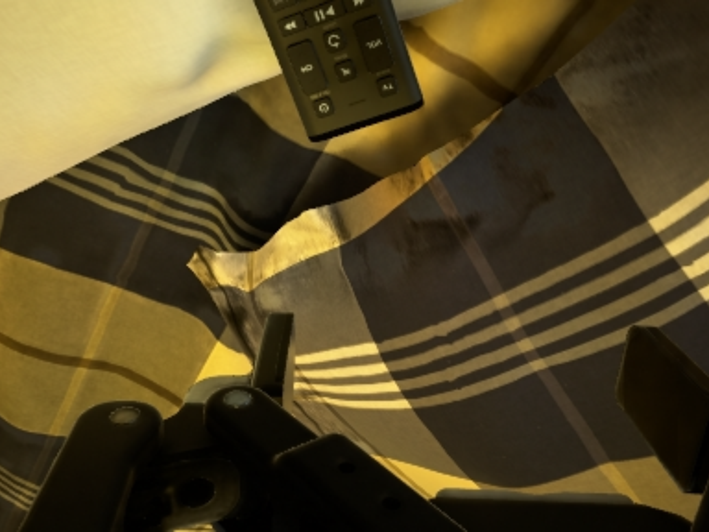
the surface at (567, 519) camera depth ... 9.3 cm
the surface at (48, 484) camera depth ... 9.0 cm
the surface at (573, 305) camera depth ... 27.6 cm
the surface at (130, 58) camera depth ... 25.3 cm
